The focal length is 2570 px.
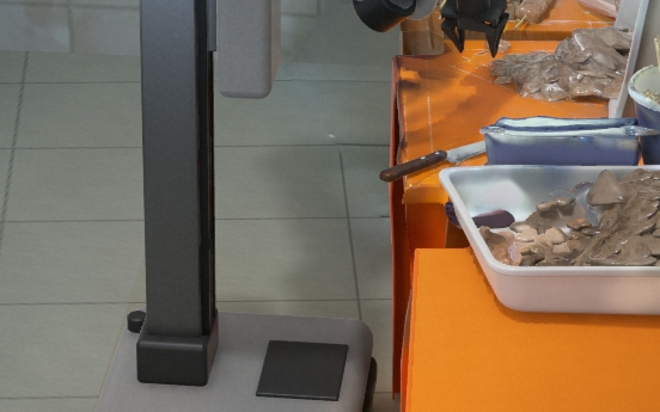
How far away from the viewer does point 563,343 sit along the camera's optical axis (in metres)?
3.702

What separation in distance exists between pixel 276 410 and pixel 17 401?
0.639 meters

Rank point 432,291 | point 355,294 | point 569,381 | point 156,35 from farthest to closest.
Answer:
1. point 355,294
2. point 156,35
3. point 432,291
4. point 569,381

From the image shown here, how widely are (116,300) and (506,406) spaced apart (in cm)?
190.8

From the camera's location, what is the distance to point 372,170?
19.337 feet

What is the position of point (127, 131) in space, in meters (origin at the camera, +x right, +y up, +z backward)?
(-0.480, 0.175, -6.067)

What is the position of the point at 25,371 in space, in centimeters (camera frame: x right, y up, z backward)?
(-59.9, -32.7, -505.0)

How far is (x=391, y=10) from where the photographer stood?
13.354 ft

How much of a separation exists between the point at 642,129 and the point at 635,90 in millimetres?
65

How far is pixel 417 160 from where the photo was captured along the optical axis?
4.205 m

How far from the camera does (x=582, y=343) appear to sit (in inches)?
145.78

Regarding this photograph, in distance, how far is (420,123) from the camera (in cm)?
438.1

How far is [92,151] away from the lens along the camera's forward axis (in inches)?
235.03

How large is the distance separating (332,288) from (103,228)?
1.864 ft

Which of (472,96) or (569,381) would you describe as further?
(472,96)

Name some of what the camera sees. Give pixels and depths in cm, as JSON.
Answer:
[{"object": "blue rectangular package", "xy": [536, 121], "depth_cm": 412.0}]

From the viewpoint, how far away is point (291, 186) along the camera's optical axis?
581.1 cm

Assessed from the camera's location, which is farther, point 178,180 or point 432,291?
point 178,180
